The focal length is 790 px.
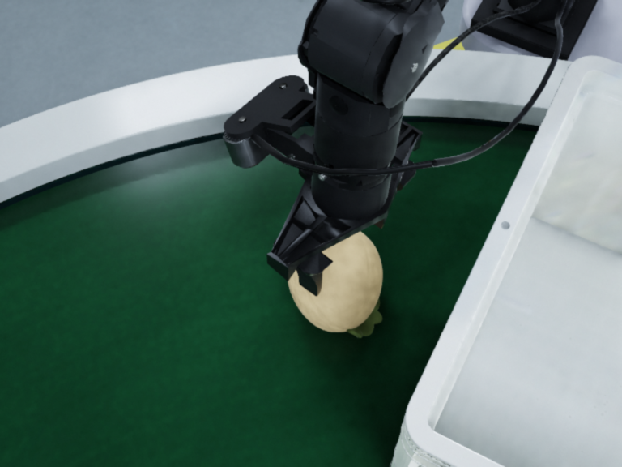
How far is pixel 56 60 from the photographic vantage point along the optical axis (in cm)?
186.0

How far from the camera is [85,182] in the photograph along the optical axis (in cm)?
78.9

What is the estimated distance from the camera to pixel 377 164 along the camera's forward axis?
52.3 centimetres

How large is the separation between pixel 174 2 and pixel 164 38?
107mm

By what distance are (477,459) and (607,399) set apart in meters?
0.281

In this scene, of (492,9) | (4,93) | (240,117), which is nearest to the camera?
(240,117)

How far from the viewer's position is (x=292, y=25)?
1869 millimetres

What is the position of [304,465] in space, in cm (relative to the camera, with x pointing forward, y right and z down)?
(66.6, -0.6, 19.5)

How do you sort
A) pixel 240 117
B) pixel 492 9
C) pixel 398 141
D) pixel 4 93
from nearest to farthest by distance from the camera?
1. pixel 240 117
2. pixel 398 141
3. pixel 492 9
4. pixel 4 93

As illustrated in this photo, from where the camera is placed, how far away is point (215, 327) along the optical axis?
2.362ft

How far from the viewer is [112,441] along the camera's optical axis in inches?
26.86

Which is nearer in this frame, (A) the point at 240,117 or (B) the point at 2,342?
(A) the point at 240,117

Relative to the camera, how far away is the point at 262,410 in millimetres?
687

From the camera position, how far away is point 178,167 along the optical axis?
2.595 ft

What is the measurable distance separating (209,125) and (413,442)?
0.434 meters

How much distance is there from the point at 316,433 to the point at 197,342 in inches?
5.32

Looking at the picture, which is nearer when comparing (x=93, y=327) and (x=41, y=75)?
(x=93, y=327)

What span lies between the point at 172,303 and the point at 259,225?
0.111m

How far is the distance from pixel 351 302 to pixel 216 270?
15.4 cm

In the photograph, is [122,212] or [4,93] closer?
[122,212]

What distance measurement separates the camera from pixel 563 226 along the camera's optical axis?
2.394 feet

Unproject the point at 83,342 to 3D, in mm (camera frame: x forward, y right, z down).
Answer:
(720, -207, 99)

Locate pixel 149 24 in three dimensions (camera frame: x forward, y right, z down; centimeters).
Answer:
(189.1, -38.6, -49.9)
